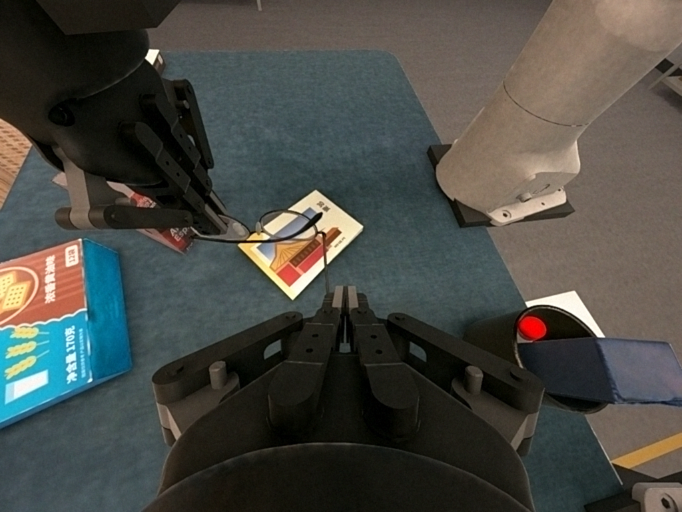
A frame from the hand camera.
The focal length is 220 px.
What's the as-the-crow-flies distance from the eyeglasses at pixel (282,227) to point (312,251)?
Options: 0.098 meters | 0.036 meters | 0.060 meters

0.098 meters

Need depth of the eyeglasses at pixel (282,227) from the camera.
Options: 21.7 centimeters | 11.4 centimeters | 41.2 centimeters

21.7 centimeters

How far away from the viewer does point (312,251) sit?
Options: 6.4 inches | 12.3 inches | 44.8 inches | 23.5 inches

12.3 inches

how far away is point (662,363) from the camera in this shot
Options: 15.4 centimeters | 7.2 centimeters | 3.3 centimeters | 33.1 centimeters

15.4 centimeters

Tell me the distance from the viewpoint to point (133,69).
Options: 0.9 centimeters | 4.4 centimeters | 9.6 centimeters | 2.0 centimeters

9.6 centimeters

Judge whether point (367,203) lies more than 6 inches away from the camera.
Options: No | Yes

Yes

